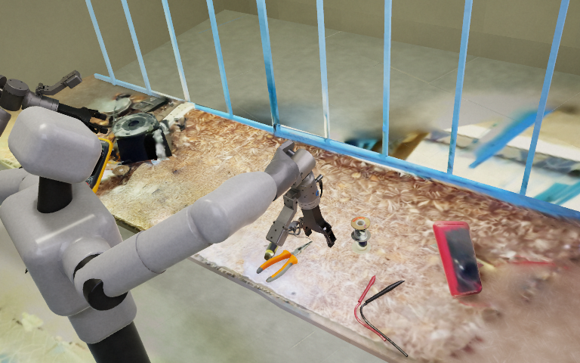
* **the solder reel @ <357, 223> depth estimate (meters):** 1.47
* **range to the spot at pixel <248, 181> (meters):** 1.04
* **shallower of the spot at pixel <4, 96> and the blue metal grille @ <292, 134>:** spot at pixel <4, 96>
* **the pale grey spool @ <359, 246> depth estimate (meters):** 1.49
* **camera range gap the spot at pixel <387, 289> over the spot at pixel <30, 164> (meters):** 0.31
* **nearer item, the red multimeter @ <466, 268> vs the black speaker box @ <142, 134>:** red multimeter
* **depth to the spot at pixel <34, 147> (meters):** 1.07
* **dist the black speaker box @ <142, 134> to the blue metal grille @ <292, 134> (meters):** 0.52
